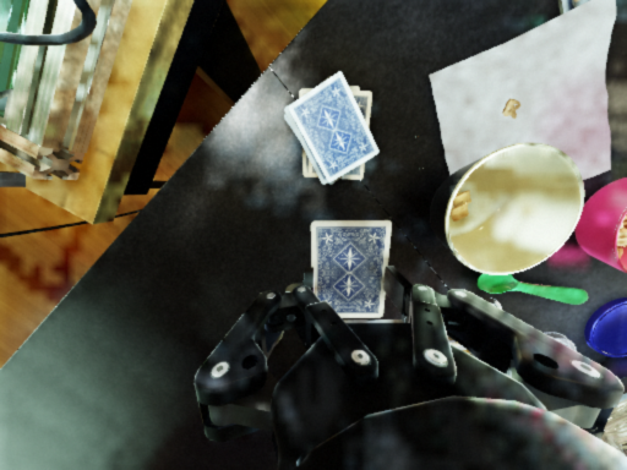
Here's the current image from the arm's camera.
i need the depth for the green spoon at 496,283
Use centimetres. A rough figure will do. 24 centimetres from the camera.
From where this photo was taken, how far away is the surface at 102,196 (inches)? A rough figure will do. It's 10 inches away.
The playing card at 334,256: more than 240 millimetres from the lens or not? No.
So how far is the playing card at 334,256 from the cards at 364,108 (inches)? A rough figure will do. The distance is about 6 inches.
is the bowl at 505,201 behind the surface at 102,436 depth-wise No.
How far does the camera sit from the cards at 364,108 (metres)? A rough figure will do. Estimated at 0.20 metres.
